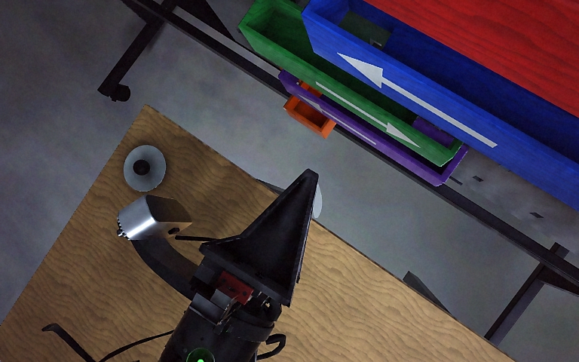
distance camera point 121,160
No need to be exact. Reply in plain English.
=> The distance from the camera to point 121,160 is 44 cm.
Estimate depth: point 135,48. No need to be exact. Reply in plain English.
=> Along the camera's viewing axis, point 135,48 is 115 cm out.
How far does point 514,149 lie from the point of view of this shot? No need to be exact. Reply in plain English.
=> The camera sees point 514,149 at a depth of 13 cm.
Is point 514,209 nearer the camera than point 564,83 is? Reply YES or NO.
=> NO
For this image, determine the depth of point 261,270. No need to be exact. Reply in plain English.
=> From where the picture was taken, point 261,270 is about 24 cm away.
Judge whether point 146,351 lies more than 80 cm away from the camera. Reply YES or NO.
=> NO
